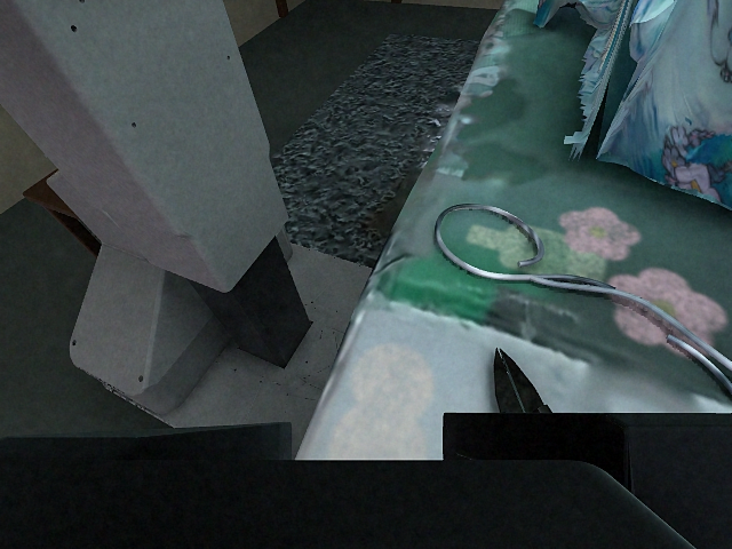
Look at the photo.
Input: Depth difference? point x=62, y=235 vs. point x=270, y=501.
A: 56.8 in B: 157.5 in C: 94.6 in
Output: A
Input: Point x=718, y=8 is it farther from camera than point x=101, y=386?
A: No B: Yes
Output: A
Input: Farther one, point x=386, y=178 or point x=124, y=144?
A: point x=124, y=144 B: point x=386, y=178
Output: B
